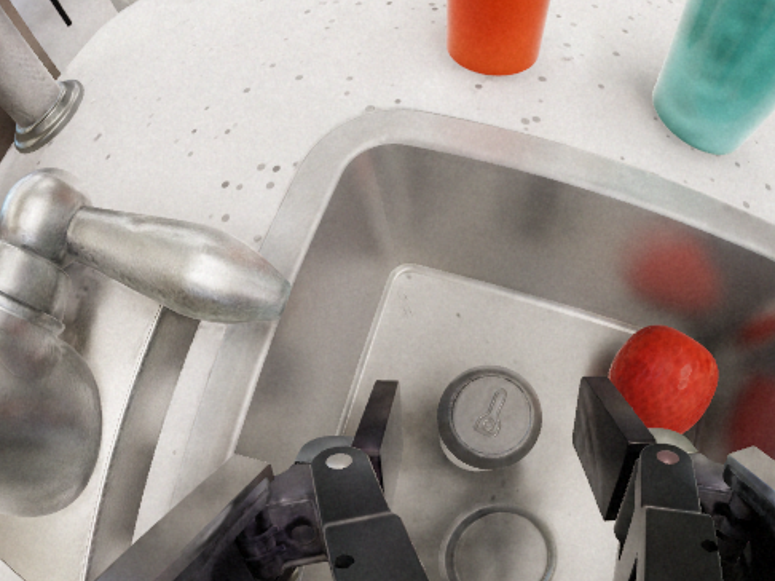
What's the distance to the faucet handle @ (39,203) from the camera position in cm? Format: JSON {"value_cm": 7}
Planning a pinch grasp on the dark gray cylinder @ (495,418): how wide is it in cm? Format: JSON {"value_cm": 3}
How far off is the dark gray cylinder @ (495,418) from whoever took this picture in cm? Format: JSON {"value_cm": 12}
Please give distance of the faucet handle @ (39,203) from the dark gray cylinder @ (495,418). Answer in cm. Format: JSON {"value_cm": 12}
